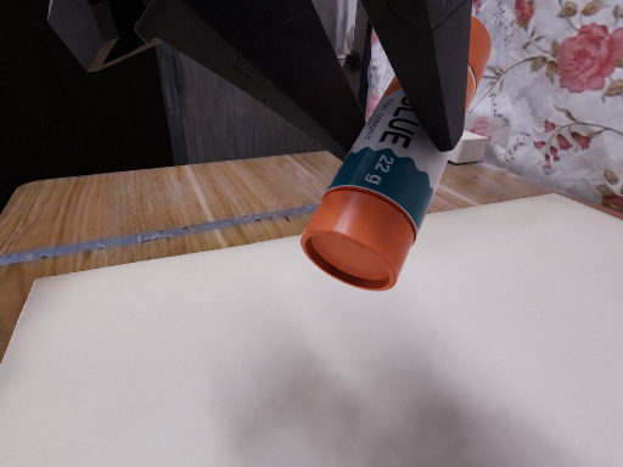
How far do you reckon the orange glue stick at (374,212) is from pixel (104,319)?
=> around 9.3 inches
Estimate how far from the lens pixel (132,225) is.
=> around 15.2 inches
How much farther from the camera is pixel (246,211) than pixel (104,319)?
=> around 7.4 inches
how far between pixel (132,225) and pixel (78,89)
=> around 55.3 inches
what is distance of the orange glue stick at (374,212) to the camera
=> around 3.2 inches
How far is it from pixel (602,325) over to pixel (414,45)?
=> around 11.7 inches
